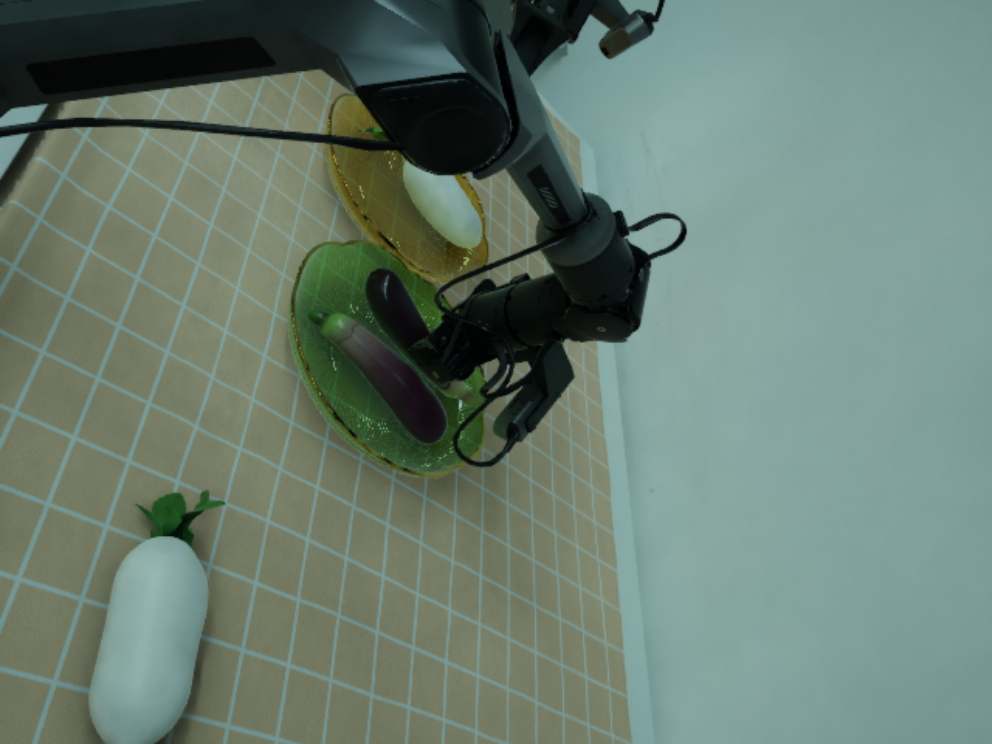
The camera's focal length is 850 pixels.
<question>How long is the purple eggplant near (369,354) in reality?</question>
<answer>Based on the photo, the length of the purple eggplant near (369,354) is estimated at 152 millimetres.</answer>
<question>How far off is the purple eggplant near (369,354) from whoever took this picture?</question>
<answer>The depth of the purple eggplant near (369,354) is 779 millimetres.</answer>
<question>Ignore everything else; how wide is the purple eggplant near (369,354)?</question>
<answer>A grasp on the purple eggplant near (369,354) requires a jaw opening of about 38 millimetres.</answer>
